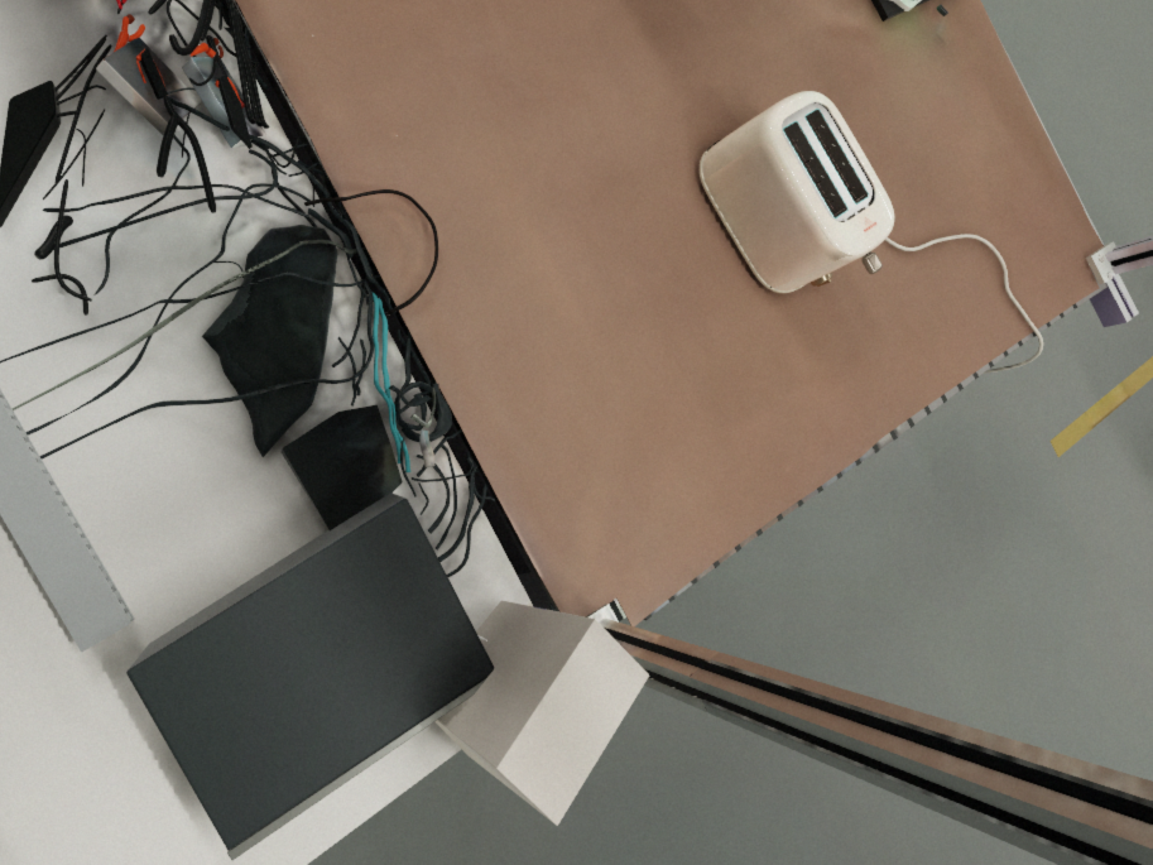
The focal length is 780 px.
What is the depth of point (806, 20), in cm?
122.5
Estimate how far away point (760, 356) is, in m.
1.101
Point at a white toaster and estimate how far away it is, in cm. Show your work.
Position in the image: (758, 186)
Opposite edges: (753, 118), (839, 267)
Size in pixels = √((839 - 753)² + (267 - 118)²) = 172 px
Real size ≈ 21.9 cm
Distance = focal length × real size / size in pixels = 780 × 21.9 / 172 = 99.3 cm
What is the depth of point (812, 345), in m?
1.133
